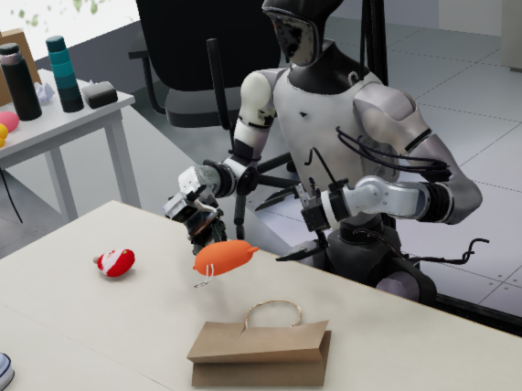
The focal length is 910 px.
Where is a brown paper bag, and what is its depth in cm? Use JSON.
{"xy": [272, 351], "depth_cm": 138.3}
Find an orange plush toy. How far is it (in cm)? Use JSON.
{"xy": [214, 265], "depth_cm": 148.1}
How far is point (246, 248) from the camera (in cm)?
151.5
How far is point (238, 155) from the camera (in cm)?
182.0
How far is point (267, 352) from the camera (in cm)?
138.5
